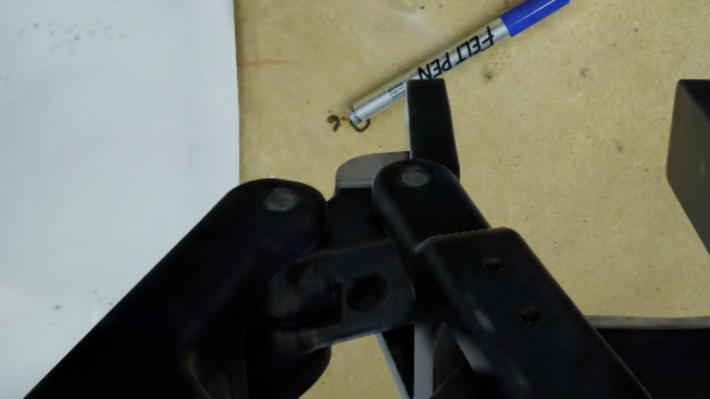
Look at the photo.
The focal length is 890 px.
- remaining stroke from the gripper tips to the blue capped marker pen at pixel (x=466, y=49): 15.2 in
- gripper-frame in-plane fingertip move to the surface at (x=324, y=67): left: 3.1 in; down: 5.4 in
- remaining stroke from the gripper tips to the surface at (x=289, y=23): 14.8 in
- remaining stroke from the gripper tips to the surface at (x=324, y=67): 15.1 in
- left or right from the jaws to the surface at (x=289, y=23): left
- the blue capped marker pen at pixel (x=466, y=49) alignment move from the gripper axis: right: 0.5 in; down: 5.0 in
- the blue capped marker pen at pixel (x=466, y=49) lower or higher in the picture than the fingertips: higher
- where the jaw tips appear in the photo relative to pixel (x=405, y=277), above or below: above
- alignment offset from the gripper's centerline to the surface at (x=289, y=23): left: 3.9 in; down: 4.2 in
